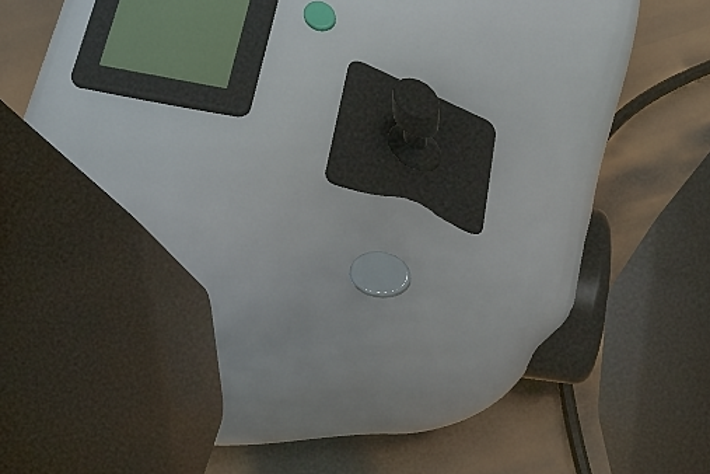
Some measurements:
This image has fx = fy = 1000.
(1) left or right to line up w/ the surface at (212, 86)?
A. left B. right
Solution: A
(2) Estimate how much forward motion is left before the fingertips come level with the surface at (212, 86).
A. 6.0 inches B. 0.7 inches C. 3.0 inches D. 1.5 inches
Solution: C
(3) Sideways move to line up with the surface at (137, 133), please.
A. left by 1.7 inches B. right by 1.7 inches
Solution: A
(4) How far should the end effector advance along its axis to be level with the surface at (137, 133)?
A. 2.8 inches B. 5.6 inches C. 11.5 inches
Solution: A
